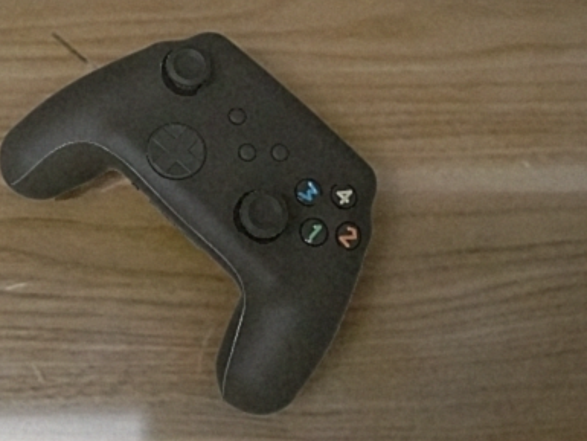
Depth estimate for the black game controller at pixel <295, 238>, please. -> 0.309 m.
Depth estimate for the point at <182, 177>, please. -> 0.298 m.
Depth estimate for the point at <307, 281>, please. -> 0.308 m.
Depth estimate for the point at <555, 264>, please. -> 0.381 m.
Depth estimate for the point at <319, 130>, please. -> 0.320 m.
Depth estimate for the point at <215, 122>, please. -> 0.308 m.
